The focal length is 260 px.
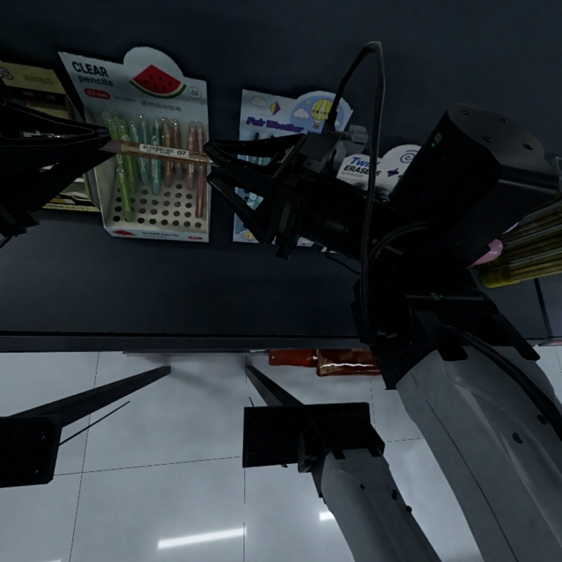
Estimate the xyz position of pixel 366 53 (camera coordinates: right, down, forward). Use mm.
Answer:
(60, -160, 184)

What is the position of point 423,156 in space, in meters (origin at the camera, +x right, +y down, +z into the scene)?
(0.087, -0.076, 0.160)

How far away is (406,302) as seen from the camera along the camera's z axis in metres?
0.160

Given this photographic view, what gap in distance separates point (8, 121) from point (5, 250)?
313 mm

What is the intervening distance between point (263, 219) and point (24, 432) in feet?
1.361

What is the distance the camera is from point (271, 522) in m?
1.412

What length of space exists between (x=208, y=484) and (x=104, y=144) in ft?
5.562

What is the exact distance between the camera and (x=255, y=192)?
0.263m

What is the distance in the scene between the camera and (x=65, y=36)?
0.293 m

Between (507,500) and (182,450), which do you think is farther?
(182,450)

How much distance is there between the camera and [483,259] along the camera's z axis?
0.471m

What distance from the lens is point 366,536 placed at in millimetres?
201

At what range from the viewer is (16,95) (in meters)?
0.338

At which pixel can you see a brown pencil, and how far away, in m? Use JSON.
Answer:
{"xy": [124, 146], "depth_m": 0.217}

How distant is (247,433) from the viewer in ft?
1.275

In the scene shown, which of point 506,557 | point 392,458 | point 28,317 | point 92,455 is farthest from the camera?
point 392,458

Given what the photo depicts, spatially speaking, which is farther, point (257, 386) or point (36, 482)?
point (257, 386)

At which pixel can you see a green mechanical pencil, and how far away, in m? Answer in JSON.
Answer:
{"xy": [123, 186], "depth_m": 0.351}

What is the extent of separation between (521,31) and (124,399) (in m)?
1.819
